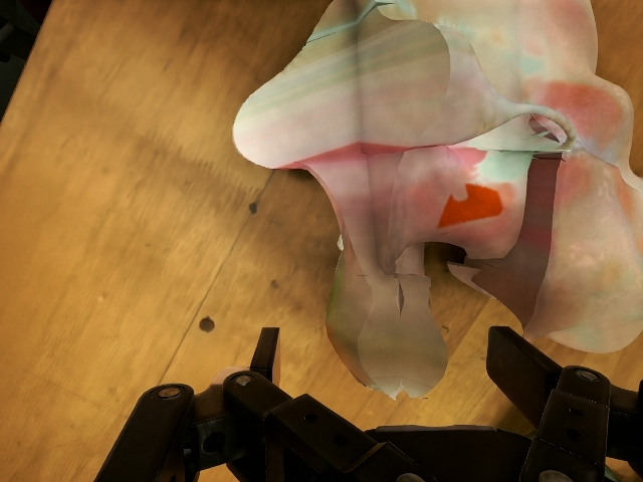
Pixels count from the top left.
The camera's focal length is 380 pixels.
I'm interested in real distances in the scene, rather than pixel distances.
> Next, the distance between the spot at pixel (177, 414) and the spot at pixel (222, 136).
160 millimeters
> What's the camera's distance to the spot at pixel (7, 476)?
246 millimeters
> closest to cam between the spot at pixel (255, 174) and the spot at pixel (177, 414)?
The spot at pixel (177, 414)
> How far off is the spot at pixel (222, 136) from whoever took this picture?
214 millimeters
